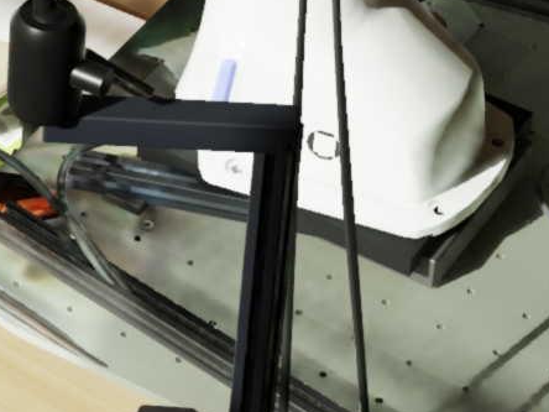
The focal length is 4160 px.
Which is closer to where the photo was taken from, the point at (486, 64) or the point at (250, 397)? -> The point at (250, 397) is closer.
Which is further into the scene, the point at (246, 274) or the point at (470, 58)? -> The farther one is the point at (470, 58).
So how far away from us is the point at (416, 167) in this picture? -> 8.7 feet, roughly.
